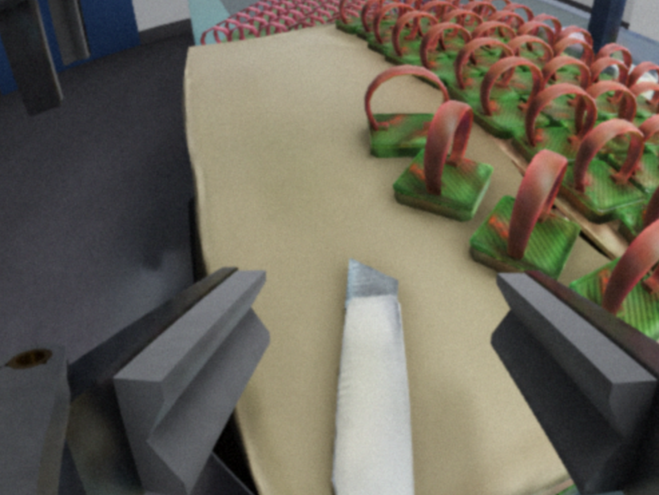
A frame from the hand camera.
In this image, which is closer: the spot at (644,398) or the white flat bar at pixel (370,444)? Tell me briefly.
=> The spot at (644,398) is closer.
Estimate the camera's range to the spot at (427,294). Tell me briefly.
=> It's about 17.8 centimeters away.
Depth of the spot at (247,224) from the viewer? Tell me briefly.
=> Around 22.0 centimeters.
Figure out whether the spot at (79,34) or the spot at (416,268) is nearer the camera. Tell me briefly.
=> The spot at (416,268) is in front.
depth from camera for the spot at (628,352)
Tell me briefly.
=> Looks like 5.5 centimeters.
Report the point-to-point distance between the white flat bar at pixel (370,444) and the spot at (427,294). Tell me briefly.
=> Around 7.2 centimeters, point to point.
